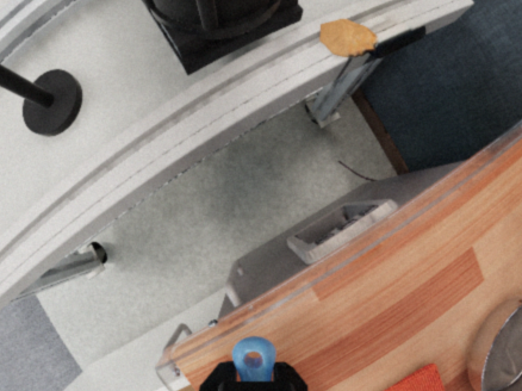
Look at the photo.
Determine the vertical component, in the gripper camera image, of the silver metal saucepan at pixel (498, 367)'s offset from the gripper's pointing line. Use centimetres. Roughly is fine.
Moving 3 centimeters down aligns it.
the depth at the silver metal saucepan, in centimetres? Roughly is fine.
Around 21 centimeters.
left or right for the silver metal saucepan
Hmm, right.
